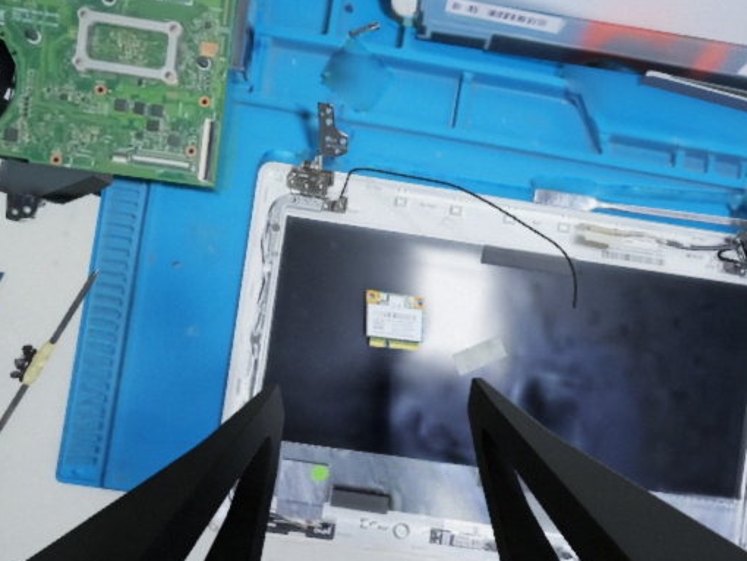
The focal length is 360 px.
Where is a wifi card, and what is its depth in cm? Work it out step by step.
Position in the image: (390, 325)
Opposite edges: (366, 317), (424, 323)
Size in the image = sqrt((424 - 366)^2 + (323 - 317)^2) = 58 px
Real size ≈ 3.1 cm
Distance = focal length * real size / size in the image = 360 * 3.1 / 58 = 19.2 cm
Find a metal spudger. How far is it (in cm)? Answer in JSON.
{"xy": [585, 201], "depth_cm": 19.5}
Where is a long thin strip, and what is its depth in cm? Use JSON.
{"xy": [675, 82], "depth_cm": 19.2}
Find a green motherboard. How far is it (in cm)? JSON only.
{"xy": [122, 90], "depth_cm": 17.1}
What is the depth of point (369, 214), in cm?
19.4
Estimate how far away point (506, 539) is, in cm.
8.7
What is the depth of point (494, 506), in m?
0.093
